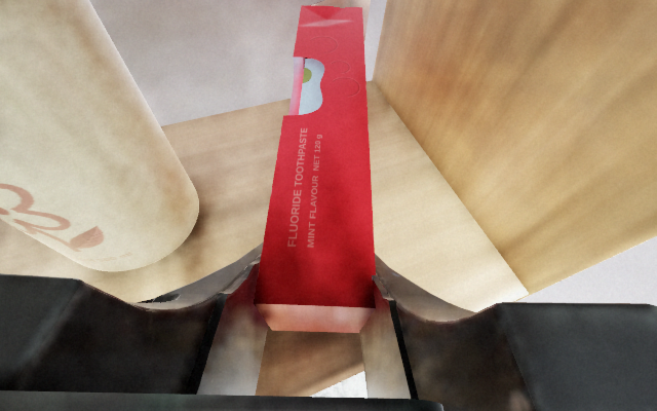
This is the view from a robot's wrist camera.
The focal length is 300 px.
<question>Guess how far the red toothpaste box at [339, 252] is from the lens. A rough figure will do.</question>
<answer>The camera's distance to the red toothpaste box at [339, 252] comes out to 11cm.</answer>
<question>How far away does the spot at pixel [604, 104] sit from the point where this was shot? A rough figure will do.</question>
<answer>Along the camera's viewing axis, the spot at pixel [604, 104] is 11cm out.</answer>
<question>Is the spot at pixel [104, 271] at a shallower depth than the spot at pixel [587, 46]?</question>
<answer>No.</answer>
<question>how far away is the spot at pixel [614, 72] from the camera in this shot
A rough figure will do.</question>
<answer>The spot at pixel [614, 72] sits 10cm from the camera.</answer>
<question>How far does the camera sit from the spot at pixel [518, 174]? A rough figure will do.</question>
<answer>From the lens, the spot at pixel [518, 174] is about 15cm away.</answer>
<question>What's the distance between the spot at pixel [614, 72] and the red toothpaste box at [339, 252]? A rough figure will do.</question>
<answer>distance from the spot at pixel [614, 72] to the red toothpaste box at [339, 252] is roughly 11cm</answer>
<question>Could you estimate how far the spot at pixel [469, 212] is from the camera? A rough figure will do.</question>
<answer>The range from the camera to the spot at pixel [469, 212] is 20cm.</answer>
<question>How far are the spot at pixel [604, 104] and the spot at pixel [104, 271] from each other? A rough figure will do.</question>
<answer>Going straight from the spot at pixel [604, 104] to the spot at pixel [104, 271] covers 24cm.</answer>
